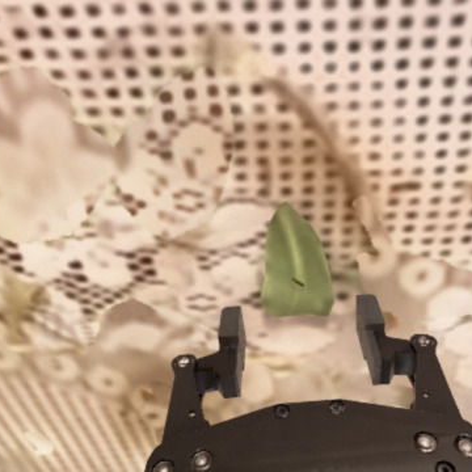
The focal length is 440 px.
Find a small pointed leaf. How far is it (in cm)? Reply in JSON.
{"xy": [307, 272], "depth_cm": 19.1}
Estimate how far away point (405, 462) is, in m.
0.113
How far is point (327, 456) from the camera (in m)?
0.116
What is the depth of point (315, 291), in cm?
19.5
